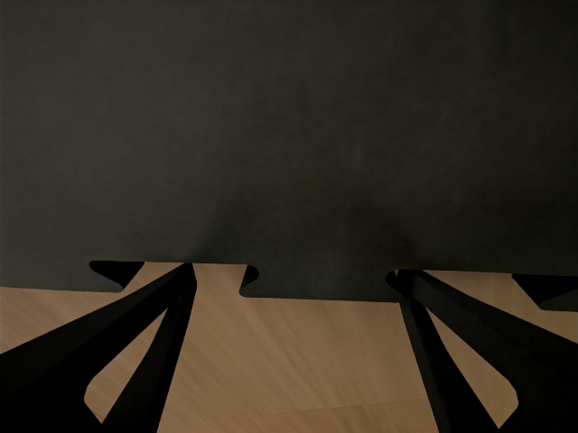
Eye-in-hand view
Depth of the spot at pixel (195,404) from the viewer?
Depth: 25 centimeters.

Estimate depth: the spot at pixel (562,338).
Somewhere near 6 centimeters.

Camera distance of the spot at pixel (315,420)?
Roughly 25 centimeters from the viewpoint.

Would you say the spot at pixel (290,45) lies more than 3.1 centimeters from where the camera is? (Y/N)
Y

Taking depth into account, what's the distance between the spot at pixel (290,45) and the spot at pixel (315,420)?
They're about 31 centimeters apart.

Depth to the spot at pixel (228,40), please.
It's roughly 6 centimeters from the lens.

